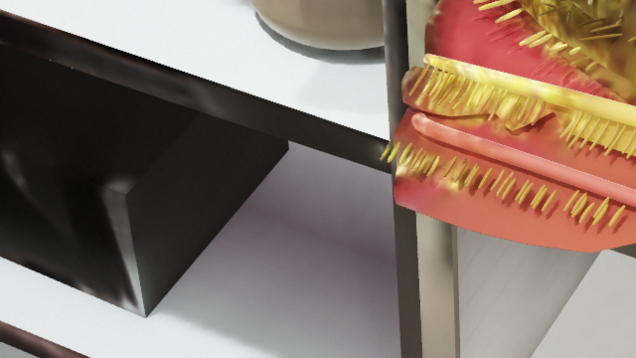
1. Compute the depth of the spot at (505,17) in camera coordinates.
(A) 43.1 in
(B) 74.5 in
(A) 43.1 in
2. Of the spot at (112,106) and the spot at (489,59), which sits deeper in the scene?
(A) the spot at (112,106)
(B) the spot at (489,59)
(A) the spot at (112,106)
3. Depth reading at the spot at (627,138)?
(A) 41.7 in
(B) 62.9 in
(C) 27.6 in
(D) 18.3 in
(A) 41.7 in
